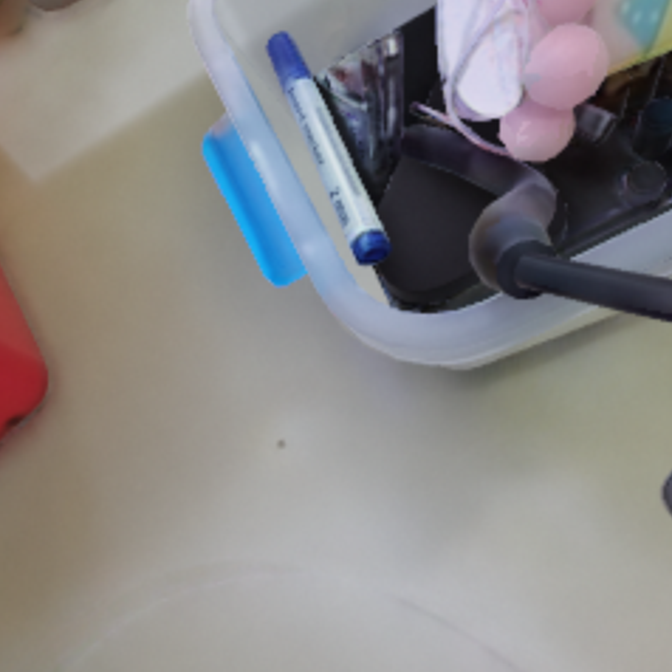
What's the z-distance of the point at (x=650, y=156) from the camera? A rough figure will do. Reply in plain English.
Roughly 30 centimetres.
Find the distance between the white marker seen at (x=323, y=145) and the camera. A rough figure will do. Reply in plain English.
About 30 centimetres.
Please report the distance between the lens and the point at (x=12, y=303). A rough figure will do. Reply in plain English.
The point at (x=12, y=303) sits about 46 centimetres away.
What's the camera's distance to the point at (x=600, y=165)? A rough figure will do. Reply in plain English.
Its depth is about 30 centimetres.
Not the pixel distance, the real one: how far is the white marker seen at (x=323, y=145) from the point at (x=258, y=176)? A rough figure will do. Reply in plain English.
Looks like 3 centimetres.
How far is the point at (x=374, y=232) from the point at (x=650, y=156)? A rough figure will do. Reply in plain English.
That's roughly 11 centimetres.
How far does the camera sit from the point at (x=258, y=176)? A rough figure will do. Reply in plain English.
The depth is 29 centimetres.
